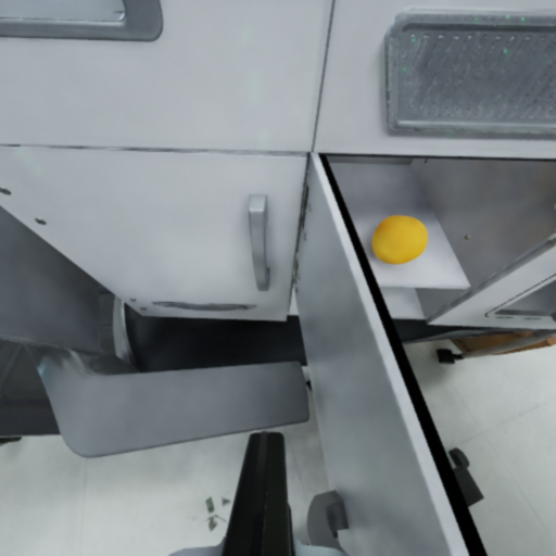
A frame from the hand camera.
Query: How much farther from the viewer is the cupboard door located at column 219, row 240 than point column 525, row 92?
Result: Approx. 4.1 inches.
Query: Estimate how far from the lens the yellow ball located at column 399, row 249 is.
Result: Approx. 10.9 inches.
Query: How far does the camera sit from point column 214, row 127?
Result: Approx. 5.3 inches.
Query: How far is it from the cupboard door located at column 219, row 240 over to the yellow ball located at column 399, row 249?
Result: Approx. 8.4 inches.
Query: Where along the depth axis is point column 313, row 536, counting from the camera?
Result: Approx. 4.7 inches.
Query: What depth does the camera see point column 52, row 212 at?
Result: Approx. 7.6 inches.
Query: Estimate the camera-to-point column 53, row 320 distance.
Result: Approx. 9.0 inches.
